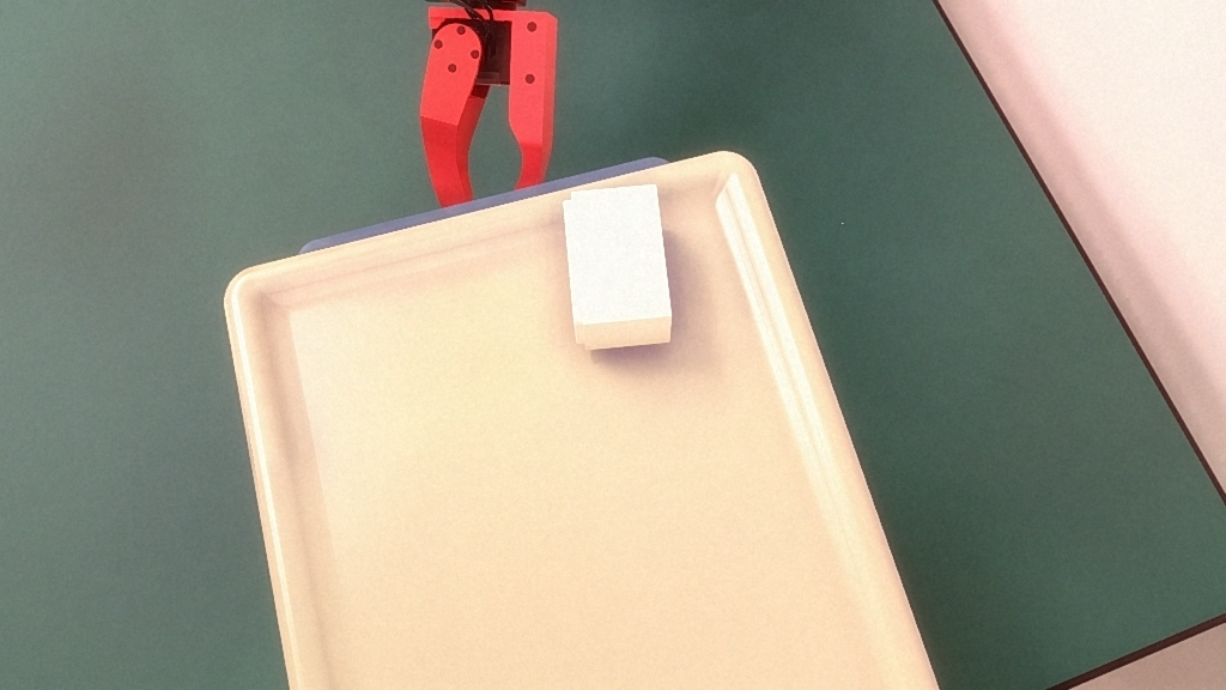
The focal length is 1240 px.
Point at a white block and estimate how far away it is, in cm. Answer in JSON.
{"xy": [611, 290], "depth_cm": 26.1}
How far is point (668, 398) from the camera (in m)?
0.273
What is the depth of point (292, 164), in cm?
48.4
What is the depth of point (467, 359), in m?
0.277
